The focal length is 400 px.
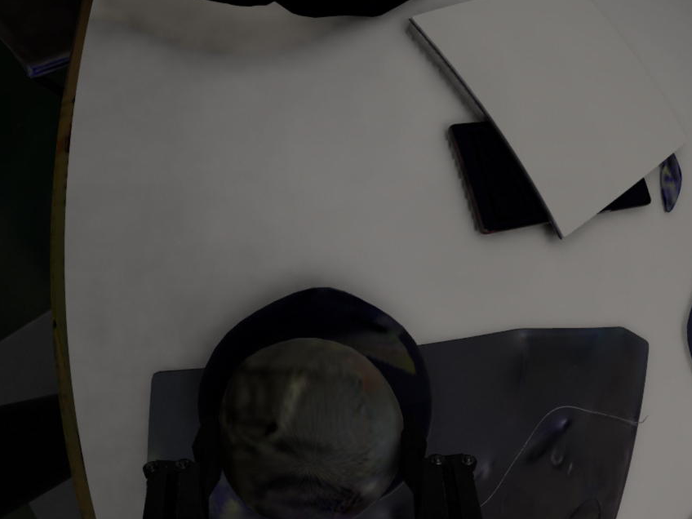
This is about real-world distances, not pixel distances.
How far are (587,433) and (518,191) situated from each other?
16.4cm

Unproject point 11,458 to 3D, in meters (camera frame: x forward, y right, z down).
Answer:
(0.277, -0.345, 0.201)

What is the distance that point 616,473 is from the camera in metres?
0.22

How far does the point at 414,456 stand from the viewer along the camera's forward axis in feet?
0.39

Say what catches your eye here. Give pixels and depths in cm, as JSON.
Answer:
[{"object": "white square slab", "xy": [552, 51], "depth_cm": 25.7}, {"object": "dark flat block", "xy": [489, 189], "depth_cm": 23.2}]

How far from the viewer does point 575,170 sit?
238 millimetres

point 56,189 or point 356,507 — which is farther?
point 56,189

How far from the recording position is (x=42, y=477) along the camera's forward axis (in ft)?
1.05

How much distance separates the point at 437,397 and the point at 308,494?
4.60 inches

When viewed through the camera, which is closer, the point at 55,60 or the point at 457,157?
the point at 457,157

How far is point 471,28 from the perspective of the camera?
0.25 metres

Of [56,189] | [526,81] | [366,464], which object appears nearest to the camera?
[366,464]

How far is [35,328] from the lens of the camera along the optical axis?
603mm

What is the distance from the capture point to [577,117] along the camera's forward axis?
0.25 metres

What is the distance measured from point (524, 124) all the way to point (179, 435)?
282mm

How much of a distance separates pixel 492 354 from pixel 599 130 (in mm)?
182

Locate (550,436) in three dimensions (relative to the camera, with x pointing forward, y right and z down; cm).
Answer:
(21.6, 13.2, 10.7)

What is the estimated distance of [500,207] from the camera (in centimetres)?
23.1
